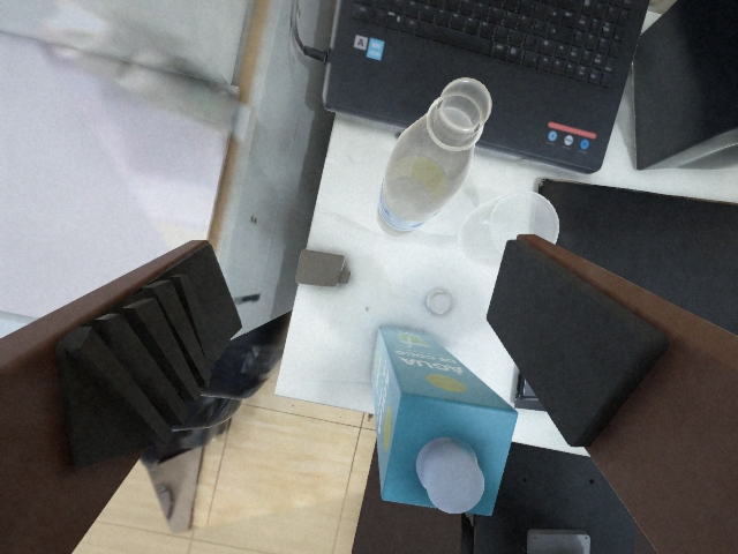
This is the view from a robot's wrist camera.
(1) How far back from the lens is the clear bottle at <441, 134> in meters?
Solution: The scene depth at the clear bottle at <441, 134> is 0.131 m.
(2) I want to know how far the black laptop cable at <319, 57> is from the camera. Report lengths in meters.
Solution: Measured from the camera, the black laptop cable at <319, 57> is 0.316 m away.
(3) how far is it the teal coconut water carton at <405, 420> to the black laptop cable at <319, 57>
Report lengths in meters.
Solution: distance from the teal coconut water carton at <405, 420> to the black laptop cable at <319, 57> is roughly 0.413 m
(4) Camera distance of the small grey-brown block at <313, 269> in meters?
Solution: From where the picture was taken, the small grey-brown block at <313, 269> is about 0.332 m away.
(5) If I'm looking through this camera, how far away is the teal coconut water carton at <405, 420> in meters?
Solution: The teal coconut water carton at <405, 420> has a depth from the camera of 0.150 m.
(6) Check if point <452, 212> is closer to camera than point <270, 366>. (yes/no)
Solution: Yes
